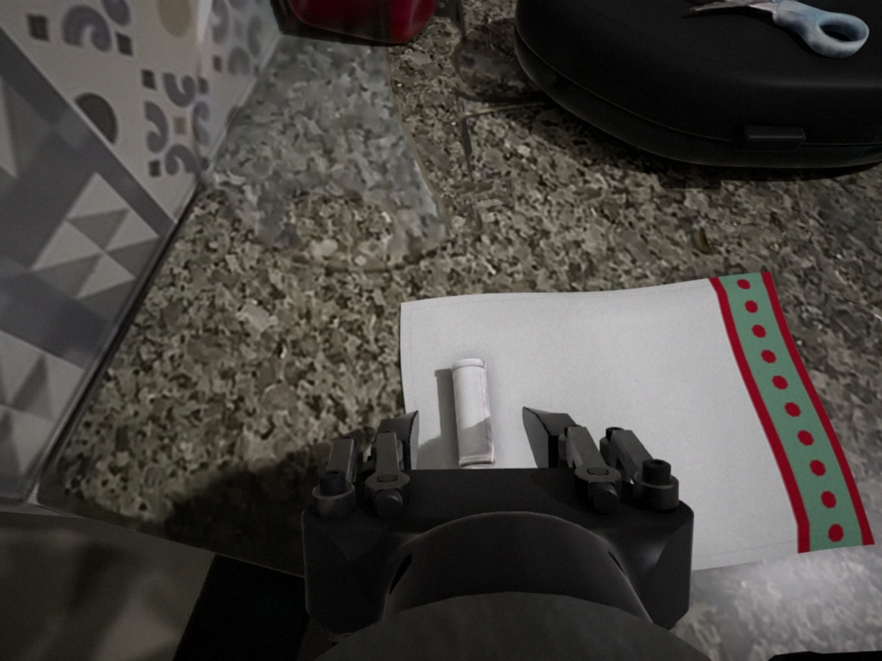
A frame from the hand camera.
Relative to my fingertips, how far to the side is the light blue scissors at (799, 22), in centimeters? Leave out the unit. Positive means left.
=> -18.1
How far does the arm still need to advance before the fingertips are even with point (830, 14), in centimeters? Leave out the unit.
=> 6.4
How would you describe where point (803, 417) is, relative to the fingers, on all three gripper axes, in centimeters? Leave out the unit. Count left and down and forward as positive.
=> -17.5, 0.9, 2.8
